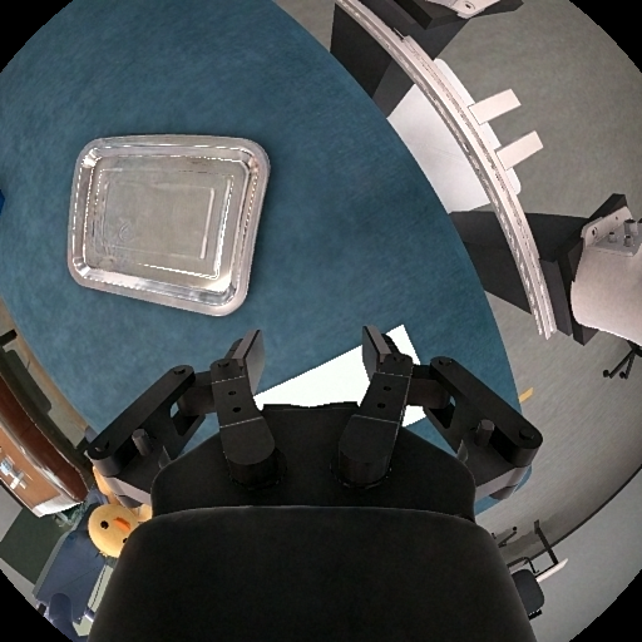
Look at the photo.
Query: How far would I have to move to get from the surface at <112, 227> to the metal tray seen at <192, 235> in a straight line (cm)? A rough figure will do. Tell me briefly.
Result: About 12 centimeters apart.
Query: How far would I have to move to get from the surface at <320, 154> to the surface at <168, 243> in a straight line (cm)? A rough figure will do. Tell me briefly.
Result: About 19 centimeters apart.
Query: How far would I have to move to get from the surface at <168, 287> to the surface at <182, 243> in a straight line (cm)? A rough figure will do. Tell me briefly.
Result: About 5 centimeters apart.
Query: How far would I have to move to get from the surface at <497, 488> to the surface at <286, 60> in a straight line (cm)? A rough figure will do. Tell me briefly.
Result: About 37 centimeters apart.
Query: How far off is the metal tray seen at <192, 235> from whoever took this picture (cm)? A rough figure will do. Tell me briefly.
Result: Its depth is about 27 centimeters.
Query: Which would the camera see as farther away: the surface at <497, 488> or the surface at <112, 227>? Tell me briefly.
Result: Farther: the surface at <112, 227>
